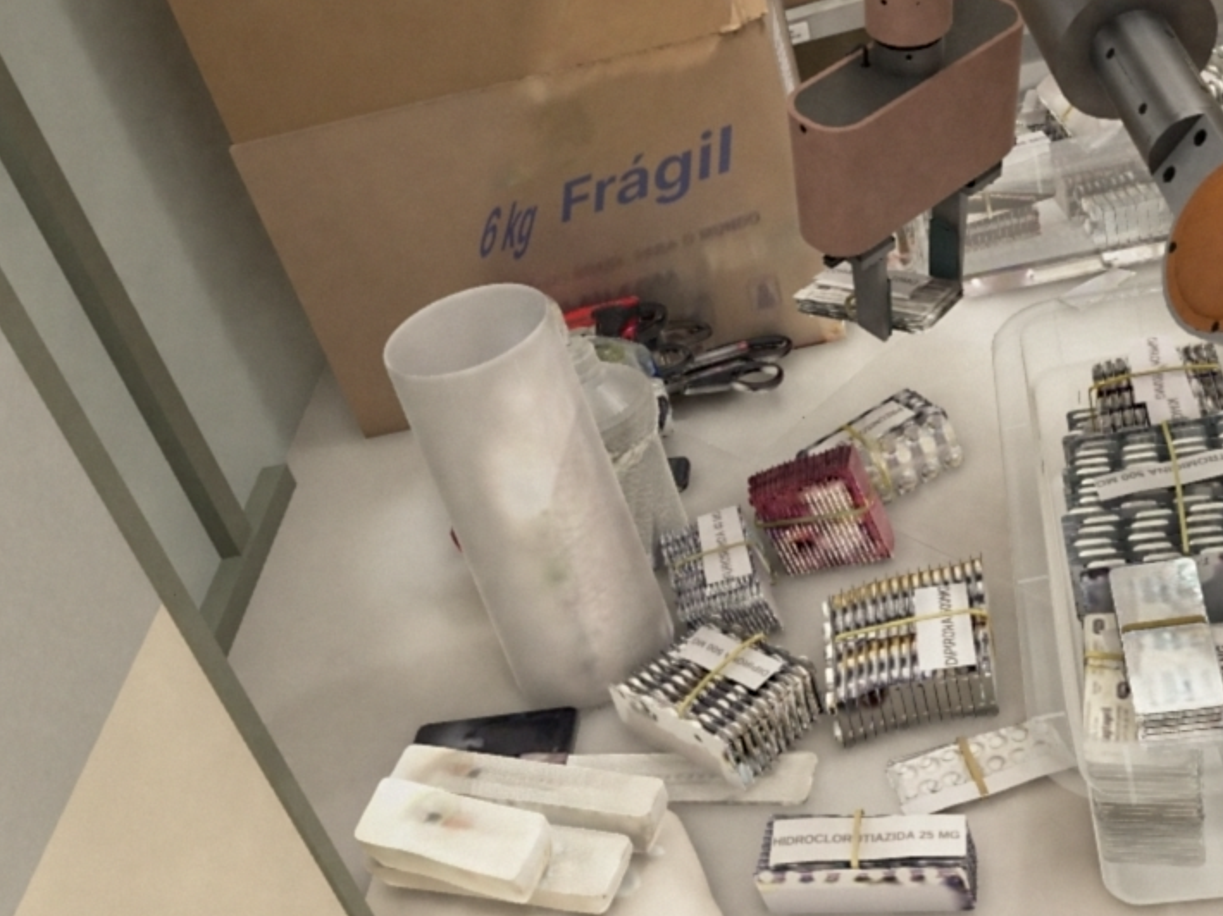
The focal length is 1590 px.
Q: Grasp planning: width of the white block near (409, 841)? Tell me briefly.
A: It measures about 39 millimetres.
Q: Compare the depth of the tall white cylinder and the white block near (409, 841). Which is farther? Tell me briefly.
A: The tall white cylinder is the more distant one.
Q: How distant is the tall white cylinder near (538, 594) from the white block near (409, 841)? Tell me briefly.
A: Roughly 161 millimetres.
